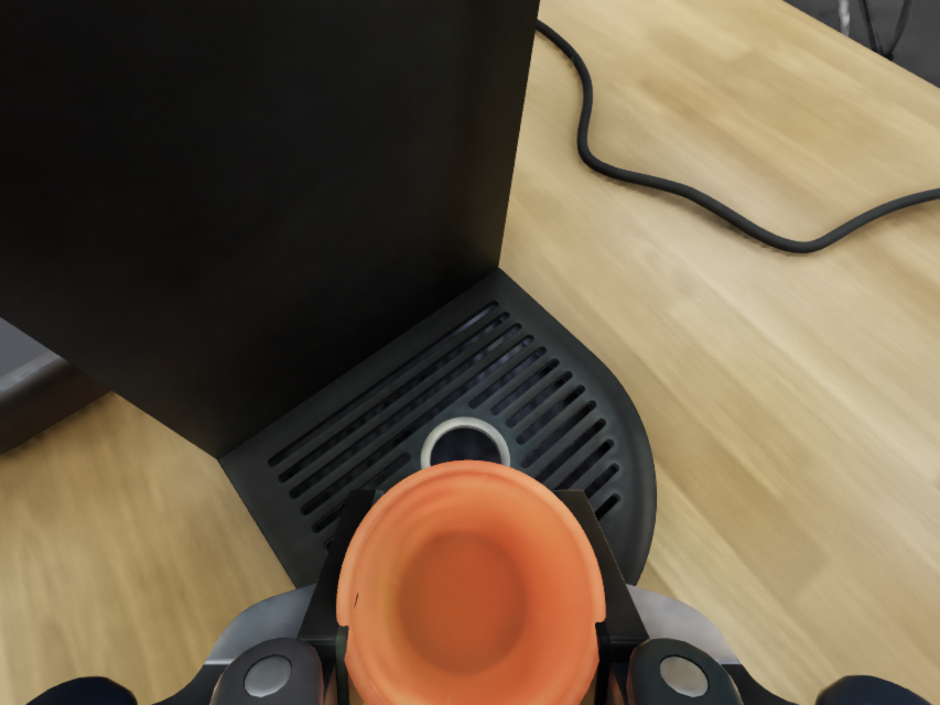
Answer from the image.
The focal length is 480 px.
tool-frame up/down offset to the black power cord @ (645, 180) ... 8.2cm up
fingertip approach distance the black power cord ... 17.0cm
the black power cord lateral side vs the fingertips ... right
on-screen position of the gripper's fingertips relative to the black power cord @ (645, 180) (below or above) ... below
